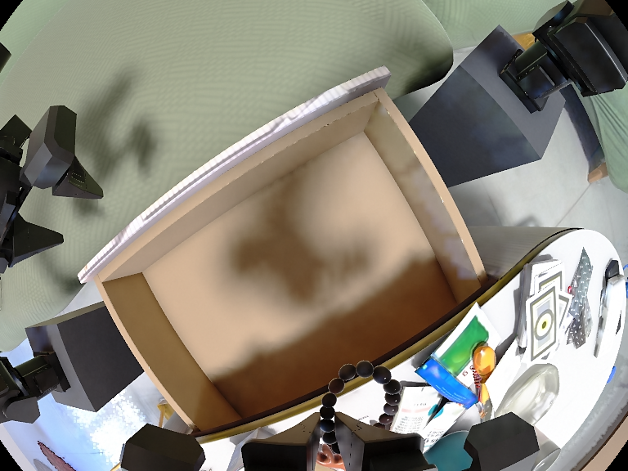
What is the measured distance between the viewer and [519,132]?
0.674 ft

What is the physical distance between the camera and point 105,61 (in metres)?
0.268

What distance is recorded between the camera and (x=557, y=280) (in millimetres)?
182

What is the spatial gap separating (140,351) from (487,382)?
15.50 inches

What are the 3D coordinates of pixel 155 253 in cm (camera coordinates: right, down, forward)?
(-21.4, 2.5, 30.3)

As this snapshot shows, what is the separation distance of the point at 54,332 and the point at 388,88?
0.623 m

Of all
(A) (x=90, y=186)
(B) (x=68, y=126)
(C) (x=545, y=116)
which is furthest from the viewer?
(C) (x=545, y=116)

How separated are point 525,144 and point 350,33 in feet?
0.889

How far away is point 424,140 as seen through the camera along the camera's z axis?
38.1 cm

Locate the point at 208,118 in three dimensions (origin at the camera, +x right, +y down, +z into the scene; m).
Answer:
(-0.143, -0.157, 0.304)

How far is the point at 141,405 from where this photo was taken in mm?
688

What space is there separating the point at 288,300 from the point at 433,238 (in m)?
0.211

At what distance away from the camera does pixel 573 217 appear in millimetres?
664

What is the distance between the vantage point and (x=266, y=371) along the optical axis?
0.344 meters

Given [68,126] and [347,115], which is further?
[347,115]

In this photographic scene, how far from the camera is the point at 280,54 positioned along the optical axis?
28.5cm

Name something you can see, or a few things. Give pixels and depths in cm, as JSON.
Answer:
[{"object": "playing card", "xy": [539, 284], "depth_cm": 18.4}, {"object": "dark bead bracelet", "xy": [395, 388], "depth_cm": 13.4}, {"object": "blue stick sachet", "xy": [442, 385], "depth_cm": 18.7}]

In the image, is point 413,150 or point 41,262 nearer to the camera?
point 413,150
